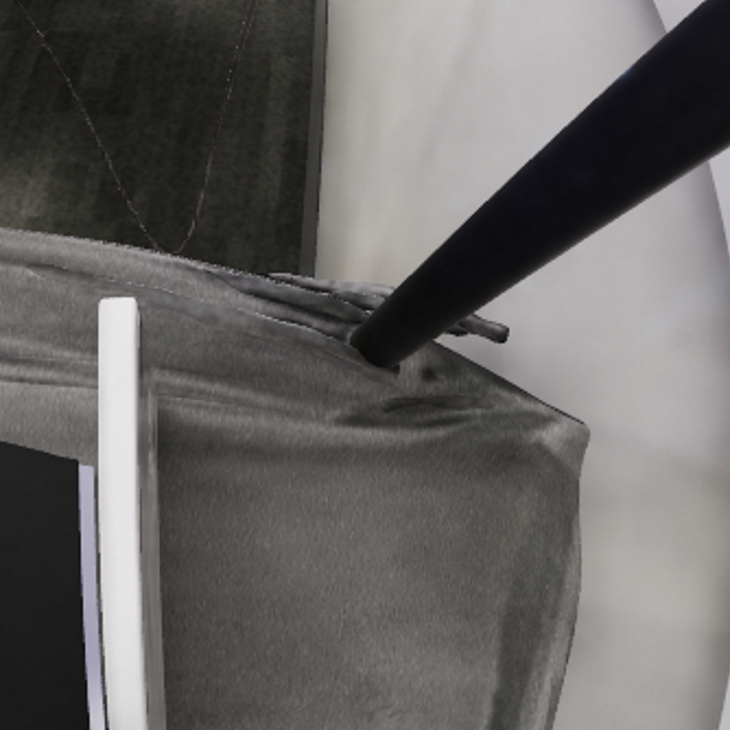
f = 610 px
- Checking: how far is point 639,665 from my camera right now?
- 236 millimeters
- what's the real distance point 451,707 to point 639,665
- 95 millimeters
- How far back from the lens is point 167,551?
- 239 millimeters
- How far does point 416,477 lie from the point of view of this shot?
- 283 millimeters
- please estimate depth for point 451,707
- 262 millimeters
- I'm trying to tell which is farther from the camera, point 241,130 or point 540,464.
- point 241,130
